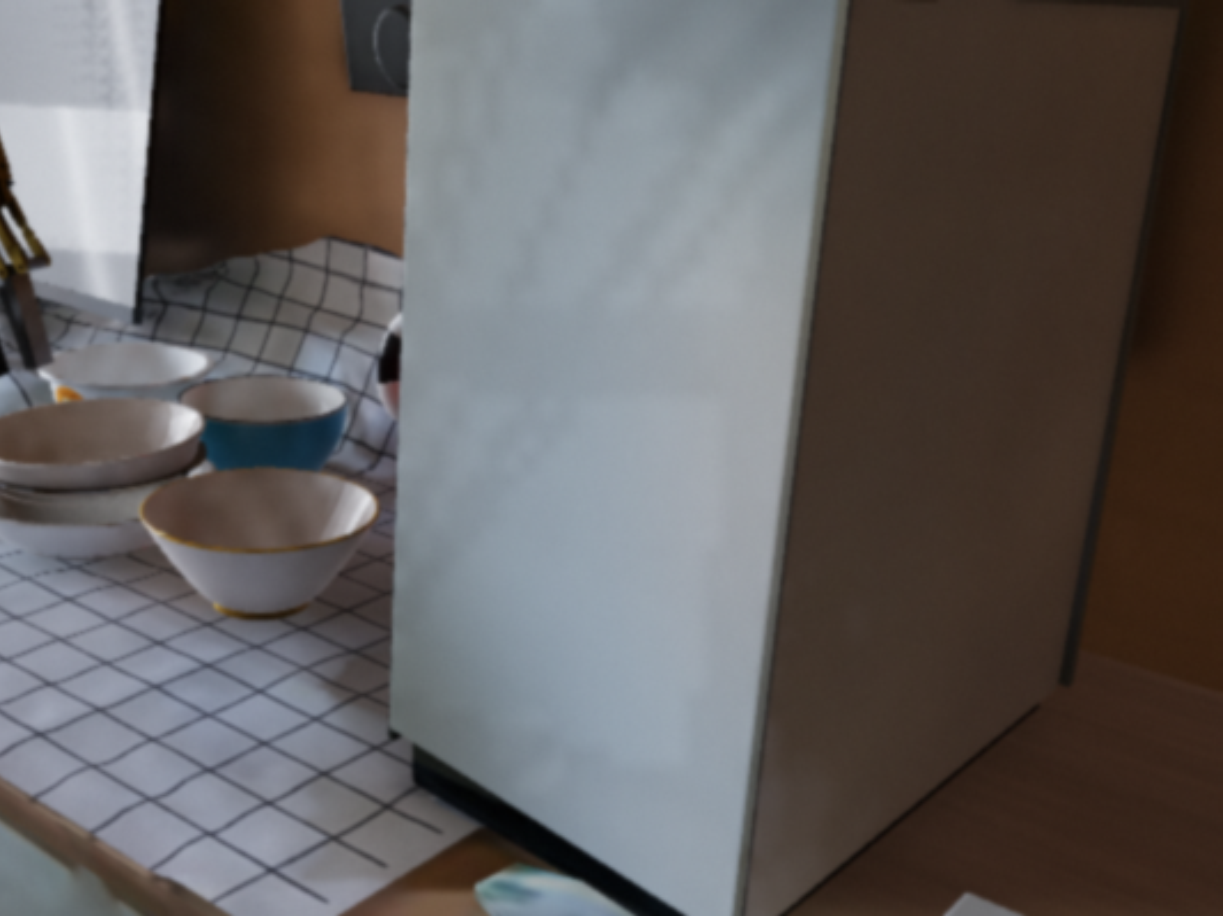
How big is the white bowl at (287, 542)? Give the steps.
True size ≈ 12.6 cm
Opposite edges: (156, 544), (359, 544)
Apparent size = 359 - 156 = 203 px
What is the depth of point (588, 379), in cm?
61.8
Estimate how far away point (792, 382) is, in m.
0.546
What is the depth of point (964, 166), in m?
0.608
